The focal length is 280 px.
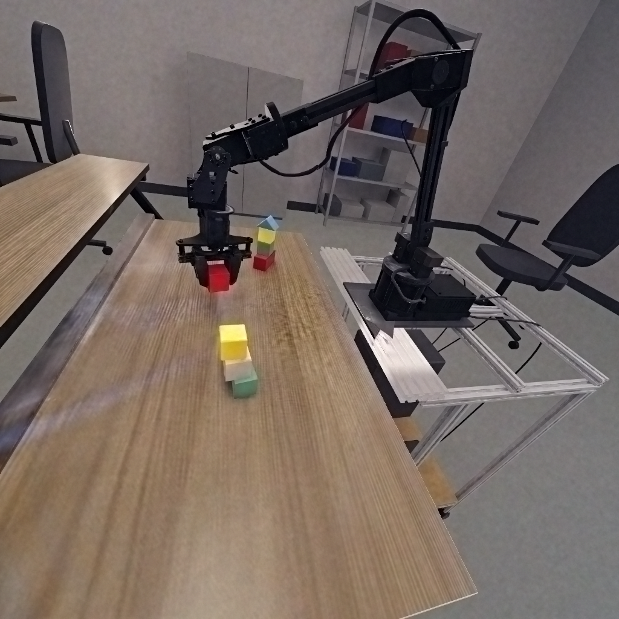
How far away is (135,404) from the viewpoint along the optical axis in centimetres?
32.6

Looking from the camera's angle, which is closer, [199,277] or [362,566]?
[362,566]

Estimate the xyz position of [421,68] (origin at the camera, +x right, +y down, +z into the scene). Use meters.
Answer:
(0.122, -0.261, 0.306)

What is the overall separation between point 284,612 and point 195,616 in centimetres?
6.5

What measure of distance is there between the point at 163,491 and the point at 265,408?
0.130 m

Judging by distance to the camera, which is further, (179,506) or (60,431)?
(60,431)

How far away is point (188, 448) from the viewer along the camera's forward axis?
0.979 ft

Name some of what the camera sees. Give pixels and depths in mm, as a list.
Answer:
- red cube [219,280]: 406 mm
- yellow cube [228,335]: 317 mm

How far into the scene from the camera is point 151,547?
23.1cm

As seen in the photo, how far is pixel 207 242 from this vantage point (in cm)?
37.2

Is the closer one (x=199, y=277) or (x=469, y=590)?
(x=469, y=590)

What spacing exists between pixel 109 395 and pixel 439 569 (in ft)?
1.257

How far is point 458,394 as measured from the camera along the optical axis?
464 mm

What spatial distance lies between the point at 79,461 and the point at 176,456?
0.087 metres

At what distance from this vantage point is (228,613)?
21.0 centimetres

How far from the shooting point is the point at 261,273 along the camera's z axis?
0.621 metres

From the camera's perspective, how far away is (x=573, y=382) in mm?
542

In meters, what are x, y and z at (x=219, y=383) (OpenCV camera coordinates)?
(-0.118, 0.097, 0.371)
